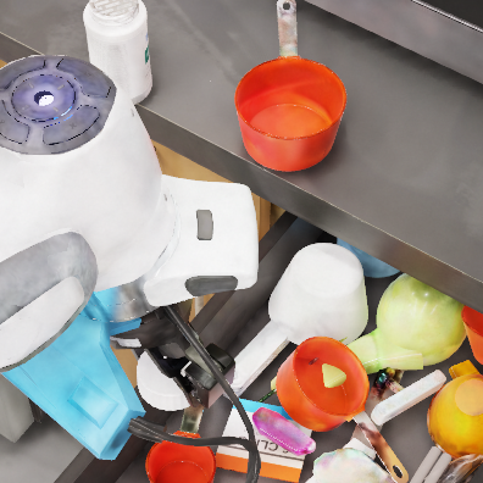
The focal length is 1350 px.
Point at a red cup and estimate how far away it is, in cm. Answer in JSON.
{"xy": [271, 96], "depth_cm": 117.2}
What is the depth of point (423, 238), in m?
1.098
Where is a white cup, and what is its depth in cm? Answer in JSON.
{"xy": [328, 277], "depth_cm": 116.2}
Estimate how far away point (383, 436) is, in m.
1.151
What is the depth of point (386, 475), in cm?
111.1
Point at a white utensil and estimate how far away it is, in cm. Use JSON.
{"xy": [378, 409], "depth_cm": 111.2}
